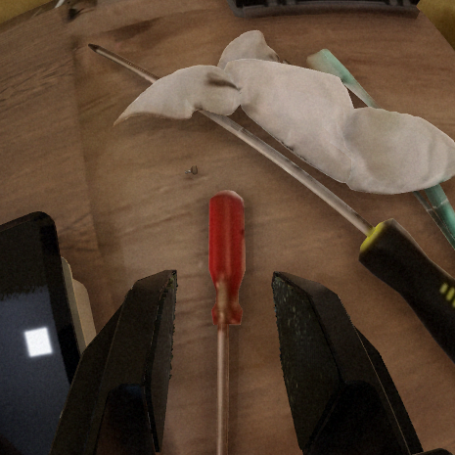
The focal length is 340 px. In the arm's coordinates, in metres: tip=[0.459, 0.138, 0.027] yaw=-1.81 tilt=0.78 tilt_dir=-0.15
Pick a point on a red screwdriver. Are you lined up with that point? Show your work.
Red screwdriver: pixel (220, 251)
Where the gripper would land if lowered straight down: (225, 291)
Offset right in the image ≈ -0.002 m
Offset up in the image ≈ 0.015 m
Image right, in the arm's axes = (cos(yaw), sin(yaw)) = (cos(-1.81), sin(-1.81)) = (-0.237, -0.972)
Image up, in the arm's axes = (-sin(yaw), cos(yaw)) = (0.972, -0.237)
Move = offset right × image right + offset up × image up = -0.002 × (-0.237, -0.972) + 0.015 × (0.972, -0.237) = (0.015, -0.002) m
New position = tip + move = (0.459, 0.138) + (0.015, -0.002) = (0.474, 0.136) m
Length of the move = √(0.015² + (-0.002)²) = 0.015 m
Lined up (within 0.02 m)? 0.015 < 0.02, so yes
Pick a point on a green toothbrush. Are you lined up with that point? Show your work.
Green toothbrush: pixel (445, 209)
Where the gripper would land if lowered straight down: (225, 291)
Offset right in the image ≈ 0.109 m
Offset up in the image ≈ 0.037 m
Image right, in the arm's axes = (cos(yaw), sin(yaw)) = (cos(-1.81), sin(-1.81)) = (-0.237, -0.972)
Image up, in the arm's axes = (-sin(yaw), cos(yaw)) = (0.972, -0.237)
Move = offset right × image right + offset up × image up = 0.109 × (-0.237, -0.972) + 0.037 × (0.972, -0.237) = (0.010, -0.115) m
New position = tip + move = (0.459, 0.138) + (0.010, -0.115) = (0.469, 0.023) m
Length of the move = √(0.010² + (-0.115)²) = 0.115 m
Lined up (within 0.02 m)? 0.115 ≥ 0.02, so no
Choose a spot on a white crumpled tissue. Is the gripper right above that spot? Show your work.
White crumpled tissue: pixel (241, 77)
Where the gripper would land if lowered straight down: (225, 291)
Offset right in the image ≈ 0.010 m
Offset up in the image ≈ 0.100 m
Image right, in the arm's axes = (cos(yaw), sin(yaw)) = (cos(-1.81), sin(-1.81)) = (-0.237, -0.972)
Image up, in the arm's axes = (-sin(yaw), cos(yaw)) = (0.972, -0.237)
Move = offset right × image right + offset up × image up = 0.010 × (-0.237, -0.972) + 0.100 × (0.972, -0.237) = (0.095, -0.033) m
New position = tip + move = (0.459, 0.138) + (0.095, -0.033) = (0.554, 0.105) m
Length of the move = √(0.095² + (-0.033)²) = 0.101 m
Lined up (within 0.02 m)? 0.101 ≥ 0.02, so no
